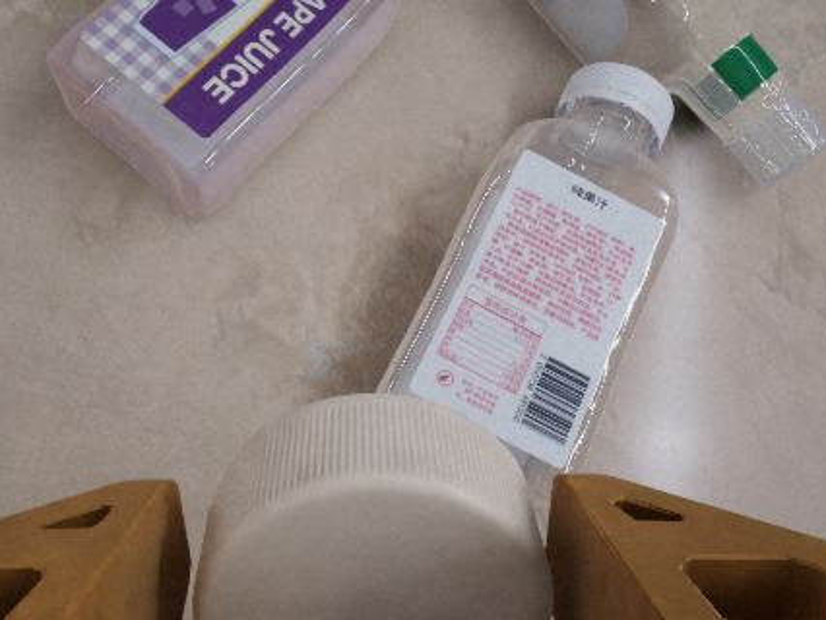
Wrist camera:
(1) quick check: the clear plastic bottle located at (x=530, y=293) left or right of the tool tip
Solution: Right, no doubt.
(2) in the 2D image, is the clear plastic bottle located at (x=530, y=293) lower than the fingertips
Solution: No.
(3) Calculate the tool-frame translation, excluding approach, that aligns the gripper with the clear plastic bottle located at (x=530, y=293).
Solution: Move the gripper 46 millimetres right and 60 millimetres down.
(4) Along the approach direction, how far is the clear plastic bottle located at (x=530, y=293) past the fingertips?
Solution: Something like 158 millimetres.
